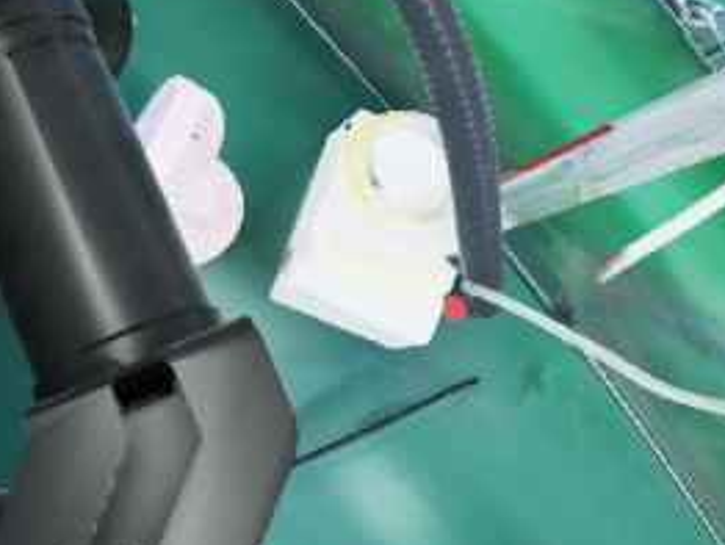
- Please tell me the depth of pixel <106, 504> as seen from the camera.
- About 248 mm.
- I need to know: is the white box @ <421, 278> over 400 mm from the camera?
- Yes.
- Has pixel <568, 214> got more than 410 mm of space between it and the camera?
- Yes.
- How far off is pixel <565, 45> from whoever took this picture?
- Pixel <565, 45> sits about 926 mm away.
